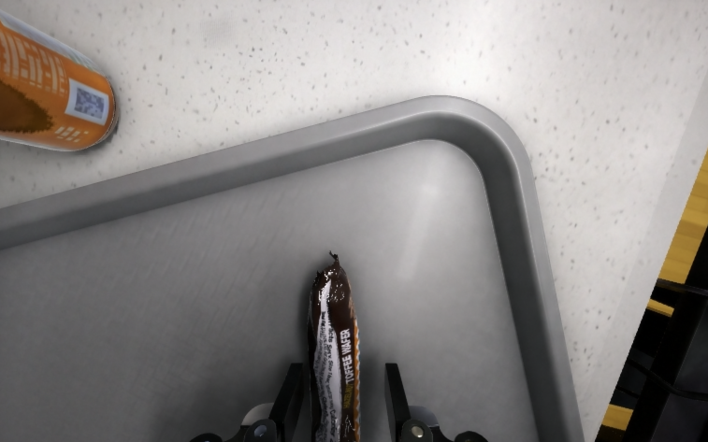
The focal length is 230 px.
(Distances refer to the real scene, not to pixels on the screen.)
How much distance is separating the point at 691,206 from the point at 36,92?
6.081ft

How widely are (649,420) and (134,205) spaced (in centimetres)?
45.0

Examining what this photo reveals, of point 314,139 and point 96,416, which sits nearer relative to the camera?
point 314,139

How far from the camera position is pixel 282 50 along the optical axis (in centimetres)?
14.3

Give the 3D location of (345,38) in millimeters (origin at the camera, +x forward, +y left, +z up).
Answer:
(143, 5, 112)

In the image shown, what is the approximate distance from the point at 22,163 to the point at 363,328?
241mm

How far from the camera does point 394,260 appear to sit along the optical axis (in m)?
0.152

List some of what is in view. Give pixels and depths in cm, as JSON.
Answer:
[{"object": "dark wrapped snack bar", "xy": [341, 360], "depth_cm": 13.3}]

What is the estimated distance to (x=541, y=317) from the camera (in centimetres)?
14.0

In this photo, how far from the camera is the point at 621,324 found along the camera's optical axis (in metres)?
0.159

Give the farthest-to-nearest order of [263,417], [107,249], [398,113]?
[107,249] → [398,113] → [263,417]

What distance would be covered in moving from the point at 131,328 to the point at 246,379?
8.3 cm

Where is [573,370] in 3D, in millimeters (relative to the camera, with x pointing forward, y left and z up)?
(161, -154, -105)

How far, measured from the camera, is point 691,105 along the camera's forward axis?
0.148 metres

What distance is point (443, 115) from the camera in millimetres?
130

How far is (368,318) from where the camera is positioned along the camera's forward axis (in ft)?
0.508

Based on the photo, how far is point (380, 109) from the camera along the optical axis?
129 millimetres

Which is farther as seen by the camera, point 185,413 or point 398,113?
point 185,413
